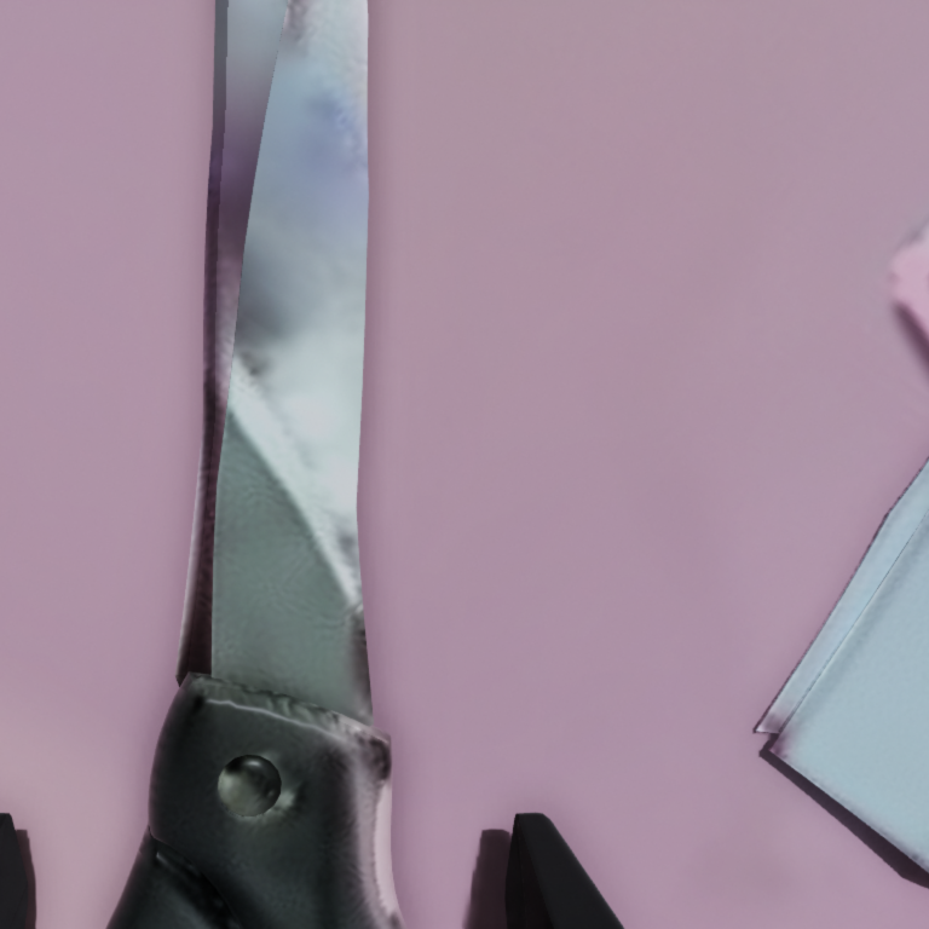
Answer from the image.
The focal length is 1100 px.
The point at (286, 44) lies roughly 8 cm from the fingertips.
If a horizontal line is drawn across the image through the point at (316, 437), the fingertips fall below it.
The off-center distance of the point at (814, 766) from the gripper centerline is 6 cm to the right.
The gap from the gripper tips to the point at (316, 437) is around 4 cm.
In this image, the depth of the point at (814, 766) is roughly 12 cm.
